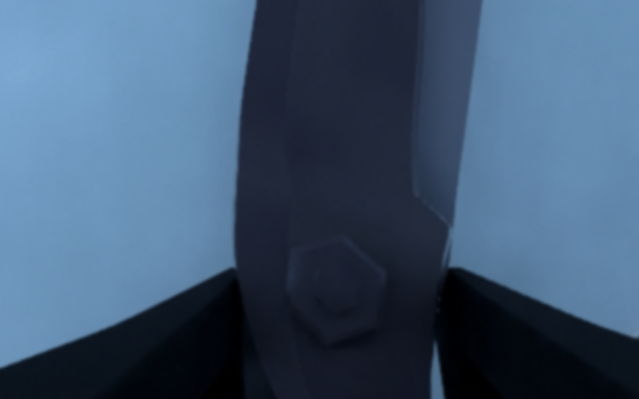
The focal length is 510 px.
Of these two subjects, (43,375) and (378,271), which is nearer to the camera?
(43,375)

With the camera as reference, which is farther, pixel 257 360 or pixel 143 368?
pixel 257 360

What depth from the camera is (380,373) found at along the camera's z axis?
67 millimetres

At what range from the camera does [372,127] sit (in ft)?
0.240

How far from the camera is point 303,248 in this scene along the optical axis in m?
0.067

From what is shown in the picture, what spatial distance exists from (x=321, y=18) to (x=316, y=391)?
50 mm

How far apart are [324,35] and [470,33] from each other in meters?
0.023

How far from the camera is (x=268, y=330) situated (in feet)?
0.218

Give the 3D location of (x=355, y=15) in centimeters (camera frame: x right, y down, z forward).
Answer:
(0.5, -2.5, 7.4)

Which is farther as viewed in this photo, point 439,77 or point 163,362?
point 439,77

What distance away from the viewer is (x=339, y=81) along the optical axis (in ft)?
0.237

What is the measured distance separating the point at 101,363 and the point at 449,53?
6.4cm

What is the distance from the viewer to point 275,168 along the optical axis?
70 mm

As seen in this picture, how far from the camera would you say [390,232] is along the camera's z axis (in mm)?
70

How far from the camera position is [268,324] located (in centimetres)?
6.7

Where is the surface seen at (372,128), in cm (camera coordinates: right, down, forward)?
(0.7, -1.0, 7.3)

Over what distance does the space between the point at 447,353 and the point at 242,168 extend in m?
0.042
